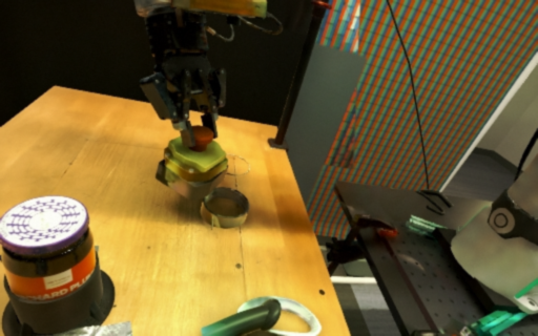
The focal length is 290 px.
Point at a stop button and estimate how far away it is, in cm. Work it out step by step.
Location: (204, 160)
Edge pixels: (177, 192), (213, 133)
Apparent size = sqrt((213 - 177)**2 + (192 - 133)**2) = 69 px
Real size ~ 10.5 cm
Depth = focal length * real size / apparent size = 290 * 10.5 / 69 = 44.1 cm
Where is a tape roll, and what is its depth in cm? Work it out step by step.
Location: (230, 221)
Edge pixels: (200, 208), (249, 208)
Apparent size = 249 - 200 = 49 px
Real size ~ 8.6 cm
Depth = focal length * real size / apparent size = 290 * 8.6 / 49 = 50.9 cm
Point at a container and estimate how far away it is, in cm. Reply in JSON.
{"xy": [56, 271], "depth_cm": 26.3}
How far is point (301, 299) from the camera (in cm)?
42.4
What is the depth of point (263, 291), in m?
0.42
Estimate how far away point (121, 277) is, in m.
0.38
